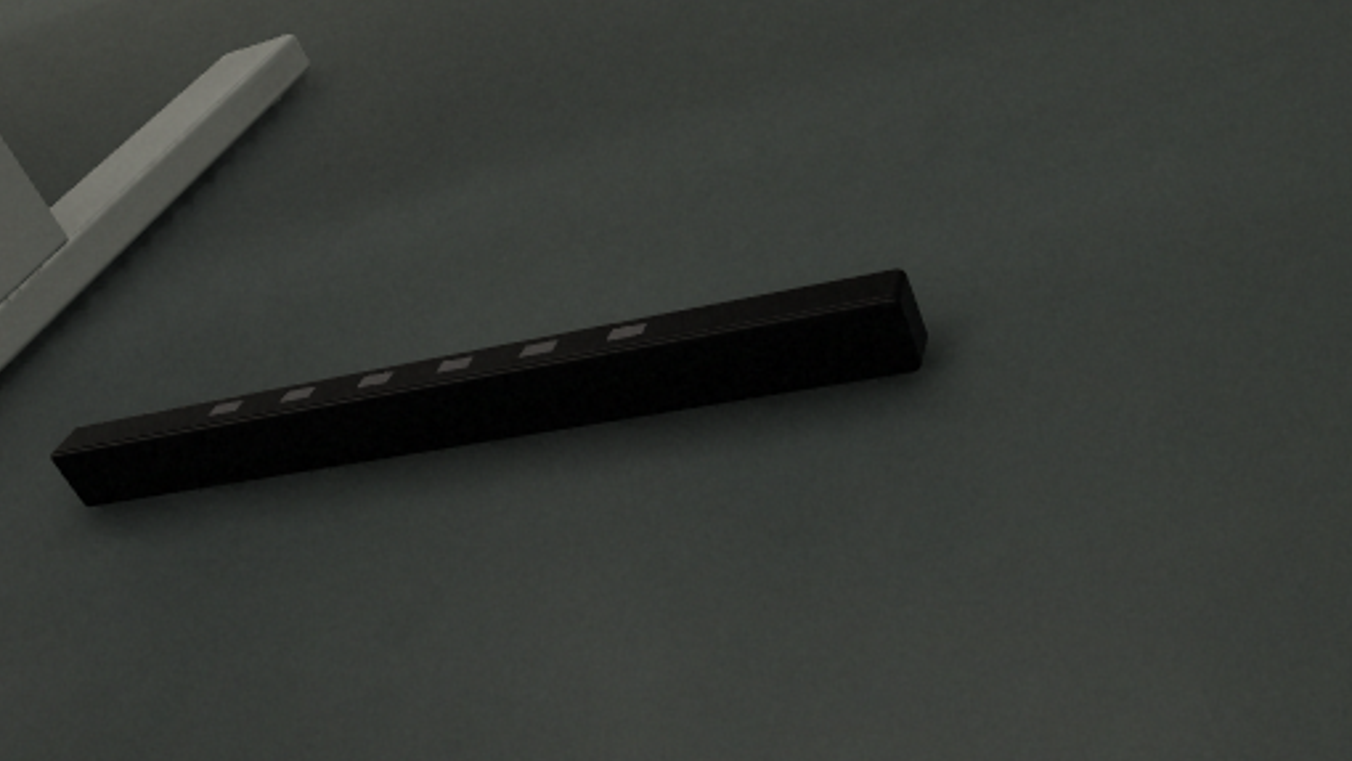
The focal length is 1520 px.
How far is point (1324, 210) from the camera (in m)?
0.422
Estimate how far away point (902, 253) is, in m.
0.490
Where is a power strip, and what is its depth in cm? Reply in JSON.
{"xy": [330, 433], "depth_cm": 50.0}
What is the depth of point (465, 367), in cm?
47.7
